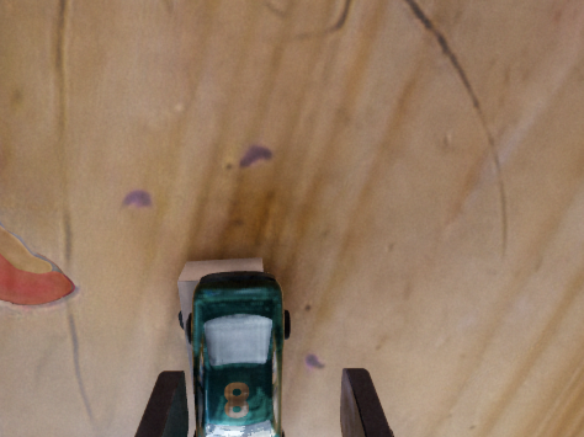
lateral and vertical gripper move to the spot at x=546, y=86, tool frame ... Right: 3.1 in, up: 3.4 in.
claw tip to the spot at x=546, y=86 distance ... 4.7 in.
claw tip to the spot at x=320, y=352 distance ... 1.2 in.
